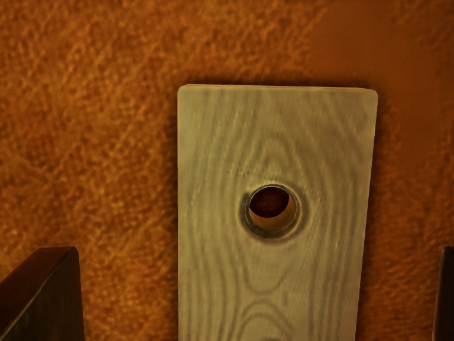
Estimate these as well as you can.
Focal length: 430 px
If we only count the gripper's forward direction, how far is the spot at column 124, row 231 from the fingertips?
1.4 cm

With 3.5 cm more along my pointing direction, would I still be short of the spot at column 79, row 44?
no

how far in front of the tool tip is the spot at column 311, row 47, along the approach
1.5 cm

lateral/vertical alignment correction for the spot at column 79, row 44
3.7 cm left, then 4.8 cm up

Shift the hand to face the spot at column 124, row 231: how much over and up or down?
2.9 cm left, then 0.5 cm up

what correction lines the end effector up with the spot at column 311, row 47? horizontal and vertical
1.3 cm right, then 4.7 cm up

